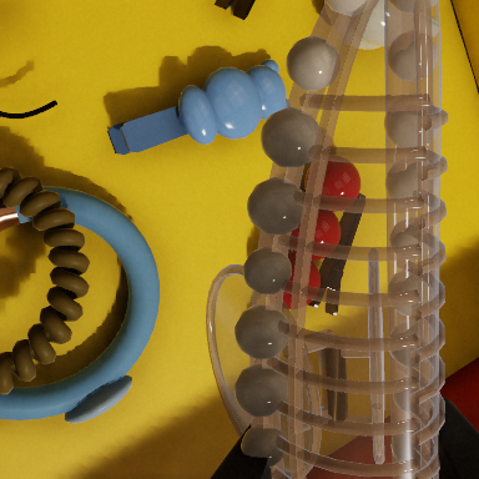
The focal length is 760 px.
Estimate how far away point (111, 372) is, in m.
0.220
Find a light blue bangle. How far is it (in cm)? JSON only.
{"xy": [89, 394], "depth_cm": 21.8}
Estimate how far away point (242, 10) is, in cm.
23.1
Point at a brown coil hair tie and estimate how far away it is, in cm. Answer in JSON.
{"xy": [66, 253], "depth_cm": 19.7}
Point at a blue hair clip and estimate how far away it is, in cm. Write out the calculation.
Location: (222, 111)
Endpoints: (113, 125), (286, 92)
Apparent size = sqrt((286 - 113)^2 + (125 - 92)^2) = 176 px
Real size: about 5.3 cm
Depth = focal length * real size / apparent size = 760 * 5.3 / 176 = 22.9 cm
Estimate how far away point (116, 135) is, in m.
0.222
